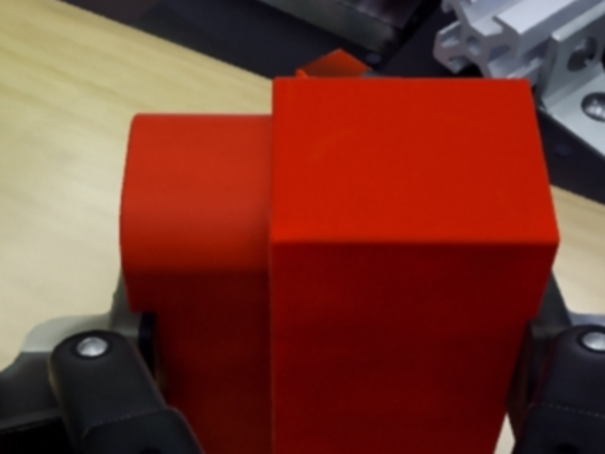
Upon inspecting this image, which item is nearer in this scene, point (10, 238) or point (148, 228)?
point (148, 228)

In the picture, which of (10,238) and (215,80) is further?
(215,80)

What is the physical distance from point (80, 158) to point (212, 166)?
17.6cm

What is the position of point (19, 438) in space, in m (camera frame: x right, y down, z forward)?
(-0.036, 0.027, 0.140)

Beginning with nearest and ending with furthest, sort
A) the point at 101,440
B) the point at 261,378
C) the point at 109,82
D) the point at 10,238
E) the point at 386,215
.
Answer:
the point at 101,440, the point at 386,215, the point at 261,378, the point at 10,238, the point at 109,82

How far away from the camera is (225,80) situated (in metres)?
0.343

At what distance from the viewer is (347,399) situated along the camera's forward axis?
0.571 feet

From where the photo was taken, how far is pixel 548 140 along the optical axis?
42.7 cm

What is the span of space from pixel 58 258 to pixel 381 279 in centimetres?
16.6

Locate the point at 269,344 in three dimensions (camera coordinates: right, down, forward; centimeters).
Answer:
(-0.5, 1.8, 16.5)

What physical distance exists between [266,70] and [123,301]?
31.2 centimetres

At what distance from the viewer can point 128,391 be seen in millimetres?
136

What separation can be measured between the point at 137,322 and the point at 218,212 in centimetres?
2.1

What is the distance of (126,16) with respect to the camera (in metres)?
1.535

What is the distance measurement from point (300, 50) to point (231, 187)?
1.082 ft

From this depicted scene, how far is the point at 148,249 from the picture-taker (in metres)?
0.148

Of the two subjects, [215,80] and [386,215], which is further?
[215,80]

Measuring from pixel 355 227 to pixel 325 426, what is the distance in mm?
49

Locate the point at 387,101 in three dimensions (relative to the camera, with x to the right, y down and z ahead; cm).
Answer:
(1.2, -1.8, 15.9)

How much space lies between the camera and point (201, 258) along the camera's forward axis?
149 mm

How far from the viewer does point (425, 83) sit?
0.161 m

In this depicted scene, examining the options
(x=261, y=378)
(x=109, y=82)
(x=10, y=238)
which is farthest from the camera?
(x=109, y=82)

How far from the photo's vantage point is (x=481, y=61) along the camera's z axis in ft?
1.376
